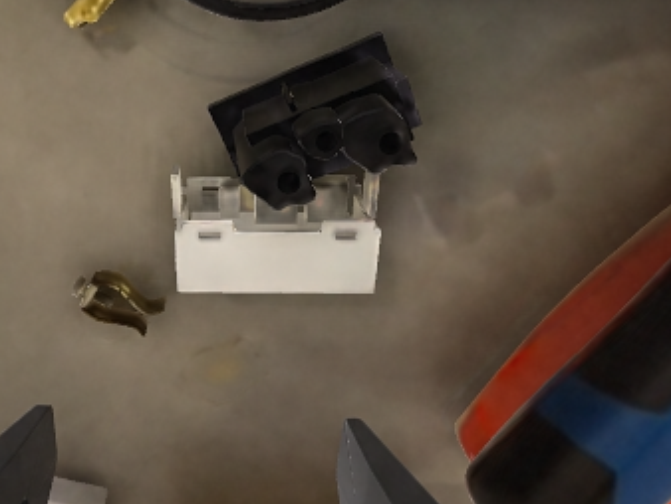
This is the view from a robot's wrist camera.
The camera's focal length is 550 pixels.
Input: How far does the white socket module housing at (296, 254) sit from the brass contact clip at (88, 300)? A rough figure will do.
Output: 6 cm.
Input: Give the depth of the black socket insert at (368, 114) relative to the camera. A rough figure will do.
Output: 10 cm.
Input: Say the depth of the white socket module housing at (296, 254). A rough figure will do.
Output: 12 cm.
